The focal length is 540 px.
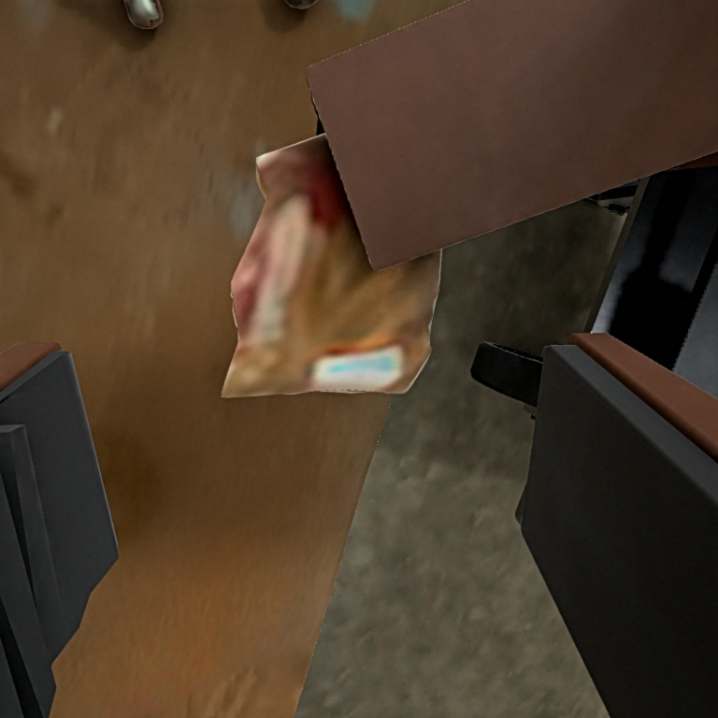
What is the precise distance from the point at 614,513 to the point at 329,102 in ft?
0.186

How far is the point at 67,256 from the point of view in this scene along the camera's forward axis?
0.175 meters

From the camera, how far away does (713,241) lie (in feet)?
1.097

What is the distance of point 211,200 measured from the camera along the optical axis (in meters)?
0.180

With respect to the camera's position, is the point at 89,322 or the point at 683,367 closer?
the point at 89,322

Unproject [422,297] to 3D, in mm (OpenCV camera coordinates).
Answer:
(10, -10, 85)

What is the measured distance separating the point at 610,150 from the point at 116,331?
0.163 m

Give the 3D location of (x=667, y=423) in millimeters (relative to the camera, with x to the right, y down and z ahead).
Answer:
(24, 5, 42)

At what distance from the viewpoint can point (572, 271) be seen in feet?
2.378

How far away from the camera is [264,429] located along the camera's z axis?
20.0 centimetres

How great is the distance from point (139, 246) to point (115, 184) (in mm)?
20

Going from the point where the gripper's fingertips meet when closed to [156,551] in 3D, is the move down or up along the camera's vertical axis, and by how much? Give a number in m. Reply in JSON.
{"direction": "down", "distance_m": 0.061}

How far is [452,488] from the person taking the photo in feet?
2.483

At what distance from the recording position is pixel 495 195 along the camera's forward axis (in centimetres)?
7.0

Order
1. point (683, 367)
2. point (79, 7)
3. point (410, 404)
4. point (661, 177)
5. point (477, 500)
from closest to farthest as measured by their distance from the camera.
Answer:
point (79, 7), point (683, 367), point (661, 177), point (410, 404), point (477, 500)

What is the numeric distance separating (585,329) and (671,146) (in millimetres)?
389

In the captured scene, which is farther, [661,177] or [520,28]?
[661,177]

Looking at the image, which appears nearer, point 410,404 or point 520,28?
point 520,28

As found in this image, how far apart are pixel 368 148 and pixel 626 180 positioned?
0.033 m

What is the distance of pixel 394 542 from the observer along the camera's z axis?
0.756 metres

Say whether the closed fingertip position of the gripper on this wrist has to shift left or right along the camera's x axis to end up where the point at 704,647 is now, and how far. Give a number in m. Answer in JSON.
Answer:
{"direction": "right", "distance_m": 0.026}

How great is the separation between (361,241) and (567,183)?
1.15 inches

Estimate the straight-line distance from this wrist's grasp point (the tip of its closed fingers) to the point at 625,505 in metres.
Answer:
0.032

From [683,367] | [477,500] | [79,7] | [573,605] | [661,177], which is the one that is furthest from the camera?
[477,500]

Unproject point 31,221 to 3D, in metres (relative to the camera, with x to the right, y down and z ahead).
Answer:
(-0.104, -0.044, 0.171)

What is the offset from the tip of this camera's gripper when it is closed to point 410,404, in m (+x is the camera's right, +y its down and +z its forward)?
(0.073, 0.050, 0.656)

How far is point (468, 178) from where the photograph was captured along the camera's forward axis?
70 millimetres
